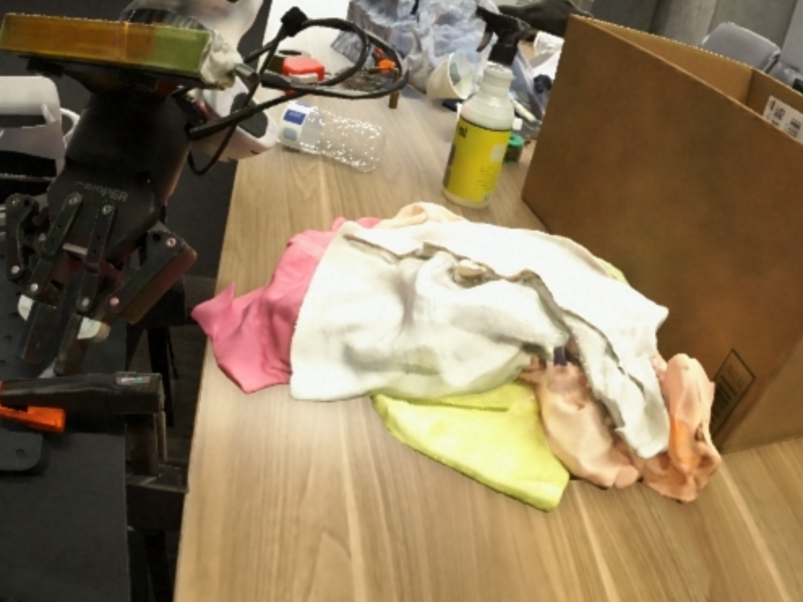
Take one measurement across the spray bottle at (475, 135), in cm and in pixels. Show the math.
True span ≈ 6.5 cm
Edge pixels: (455, 130), (507, 143)
Span in the image = sqrt((507 - 455)^2 + (143 - 130)^2) = 54 px
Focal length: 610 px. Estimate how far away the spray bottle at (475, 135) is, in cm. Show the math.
Depth = focal length * true span / span in the image = 610 * 6.5 / 54 = 73.4 cm
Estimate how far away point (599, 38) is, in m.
0.601
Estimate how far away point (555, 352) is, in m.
0.420
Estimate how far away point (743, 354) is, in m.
0.425
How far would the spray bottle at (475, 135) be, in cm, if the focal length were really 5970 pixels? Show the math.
Depth = focal length * true span / span in the image = 5970 * 6.5 / 54 = 718.6 cm
